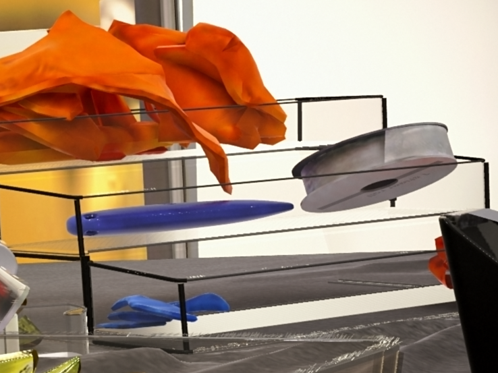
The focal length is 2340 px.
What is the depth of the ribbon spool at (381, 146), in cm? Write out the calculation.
Physical span: about 6.9 cm
Opposite edges: (313, 153), (449, 141)
Span in pixels = sqrt((449 - 313)^2 + (153 - 141)^2) = 137 px
Depth = focal length * physical span / span in pixels = 2340 * 6.9 / 137 = 117.9 cm
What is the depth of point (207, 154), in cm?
117.5
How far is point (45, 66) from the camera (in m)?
1.147
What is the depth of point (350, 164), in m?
1.157
